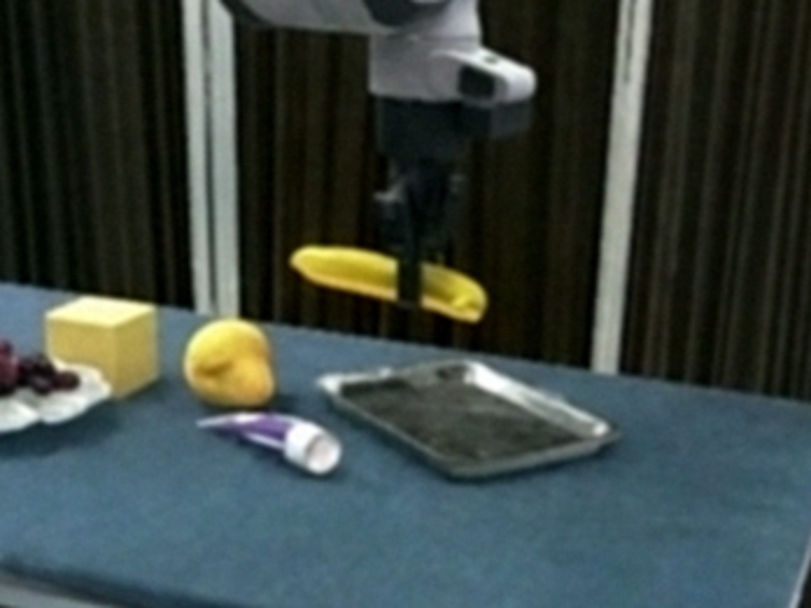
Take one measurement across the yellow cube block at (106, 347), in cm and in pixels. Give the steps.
True span: about 9.5 cm
Edge pixels: (46, 350), (155, 346)
Apparent span = sqrt((155 - 46)^2 + (350 - 346)^2) = 109 px
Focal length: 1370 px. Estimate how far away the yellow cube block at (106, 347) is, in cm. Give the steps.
Distance = focal length * true span / apparent span = 1370 * 9.5 / 109 = 119.4 cm
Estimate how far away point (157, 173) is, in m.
1.566
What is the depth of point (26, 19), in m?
1.544
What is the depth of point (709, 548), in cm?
98.5
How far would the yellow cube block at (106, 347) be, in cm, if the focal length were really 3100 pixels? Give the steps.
Distance = focal length * true span / apparent span = 3100 * 9.5 / 109 = 270.2 cm
